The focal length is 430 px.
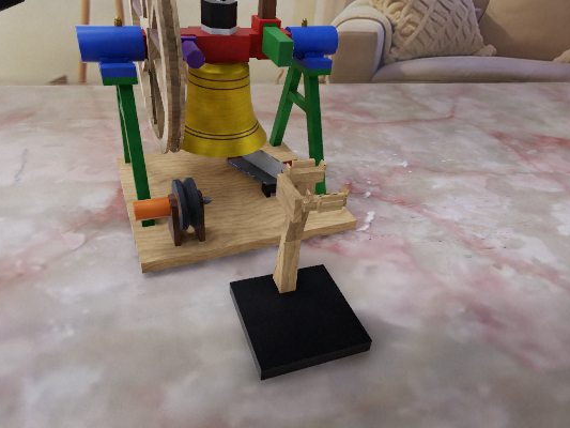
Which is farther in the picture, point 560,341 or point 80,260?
point 80,260

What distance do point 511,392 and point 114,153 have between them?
0.446 metres

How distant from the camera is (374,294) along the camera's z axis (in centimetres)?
33.6

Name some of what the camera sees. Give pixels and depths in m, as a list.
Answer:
- bell (211, 87): 0.371 m
- wheel (170, 73): 0.292 m
- pulley axle (155, 209): 0.326 m
- nut (218, 11): 0.349 m
- bearing (316, 39): 0.394 m
- stand (311, 325): 0.291 m

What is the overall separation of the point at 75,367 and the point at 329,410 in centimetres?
15.5

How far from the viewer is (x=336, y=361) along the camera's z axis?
0.282m

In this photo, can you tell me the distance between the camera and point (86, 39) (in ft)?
1.070

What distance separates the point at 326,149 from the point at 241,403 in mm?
362

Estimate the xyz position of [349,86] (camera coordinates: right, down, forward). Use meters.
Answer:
(0.116, -0.230, 0.778)

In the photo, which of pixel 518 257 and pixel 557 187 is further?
pixel 557 187

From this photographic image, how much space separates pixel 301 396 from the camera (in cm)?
26.0

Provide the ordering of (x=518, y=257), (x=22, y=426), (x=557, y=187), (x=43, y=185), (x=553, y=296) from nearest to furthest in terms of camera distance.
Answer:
1. (x=22, y=426)
2. (x=553, y=296)
3. (x=518, y=257)
4. (x=43, y=185)
5. (x=557, y=187)

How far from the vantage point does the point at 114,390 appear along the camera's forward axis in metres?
0.257

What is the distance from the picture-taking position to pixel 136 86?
69.4 cm

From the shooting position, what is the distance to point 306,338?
11.09 inches

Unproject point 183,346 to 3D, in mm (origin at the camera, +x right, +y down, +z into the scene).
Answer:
(-66, 86, 285)

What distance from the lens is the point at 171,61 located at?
0.947 feet

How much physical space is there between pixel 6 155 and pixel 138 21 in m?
0.211
